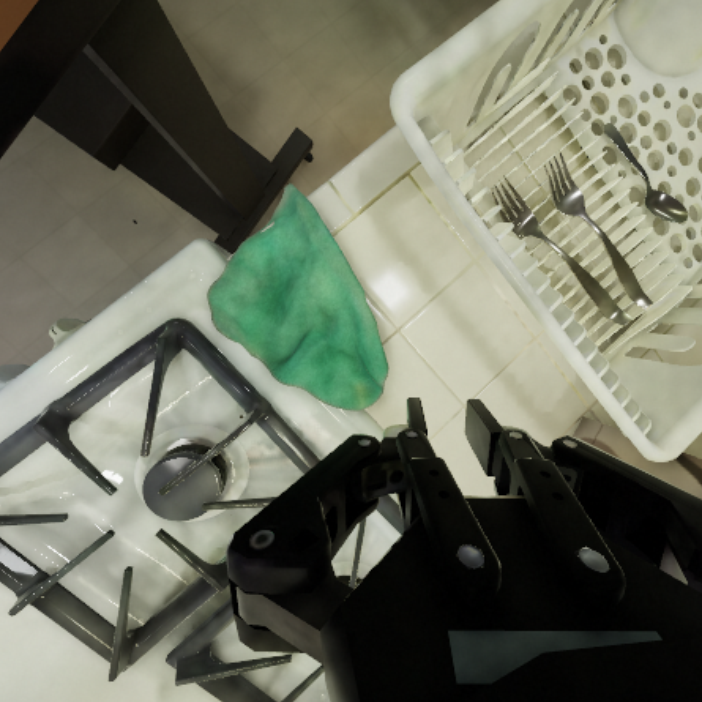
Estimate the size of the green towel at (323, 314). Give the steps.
Real size ~ 17.6 cm
Edge pixels: (240, 245), (388, 368)
Apparent size = sqrt((388 - 240)**2 + (368 - 245)**2) = 192 px
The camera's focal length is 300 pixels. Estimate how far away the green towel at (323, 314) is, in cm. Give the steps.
Depth = focal length * real size / apparent size = 300 * 17.6 / 192 = 27.5 cm
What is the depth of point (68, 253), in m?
1.027
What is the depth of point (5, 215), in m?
0.990
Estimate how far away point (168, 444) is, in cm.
29.9
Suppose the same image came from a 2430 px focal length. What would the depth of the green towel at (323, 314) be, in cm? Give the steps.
Depth = focal length * real size / apparent size = 2430 * 17.6 / 192 = 222.8 cm
